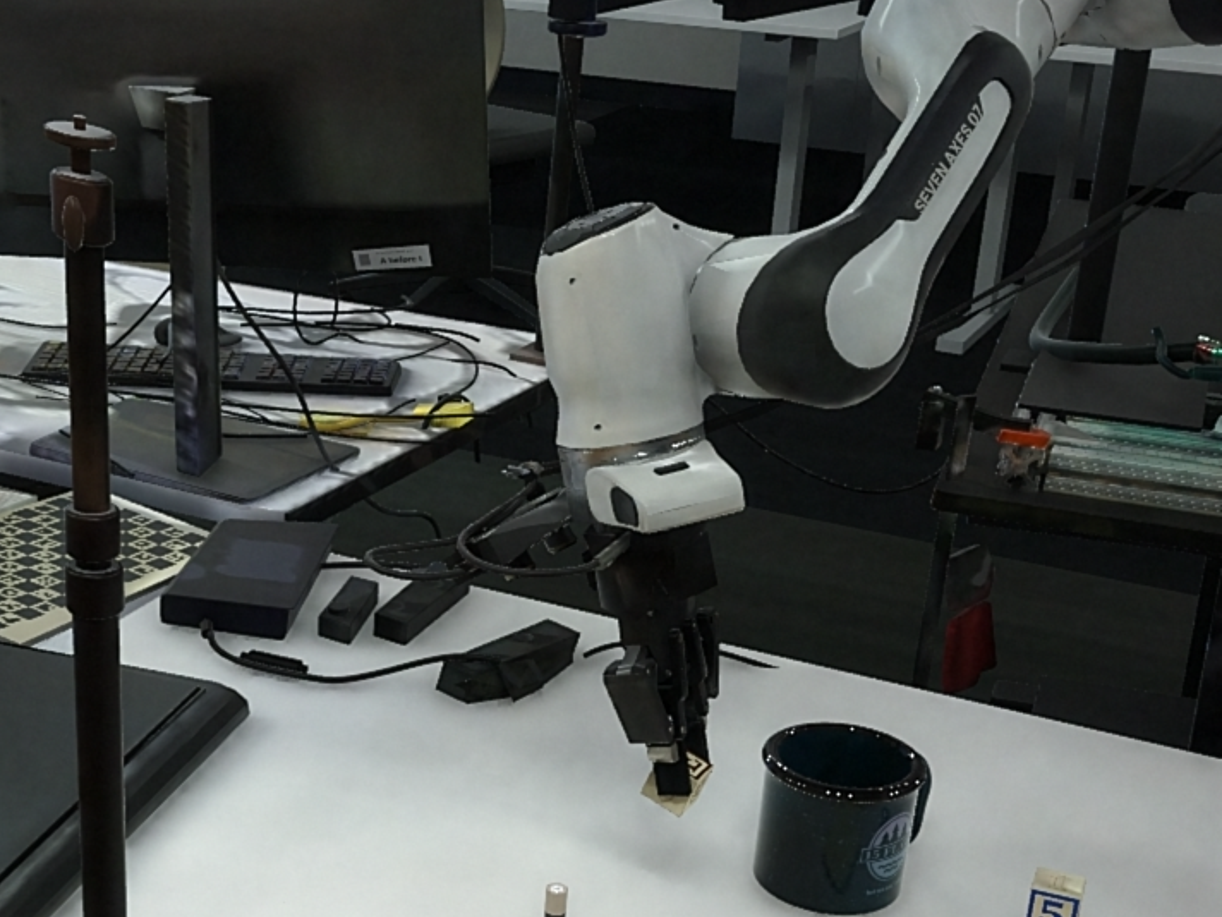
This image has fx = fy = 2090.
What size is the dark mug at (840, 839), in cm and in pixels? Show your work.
Real size ≈ 13.1 cm
Endpoints: (834, 914), (850, 725)
Apparent size = √((850 - 834)² + (914 - 725)²) = 190 px
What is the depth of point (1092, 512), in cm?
167.5
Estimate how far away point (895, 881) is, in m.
1.355
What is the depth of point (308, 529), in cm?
186.7
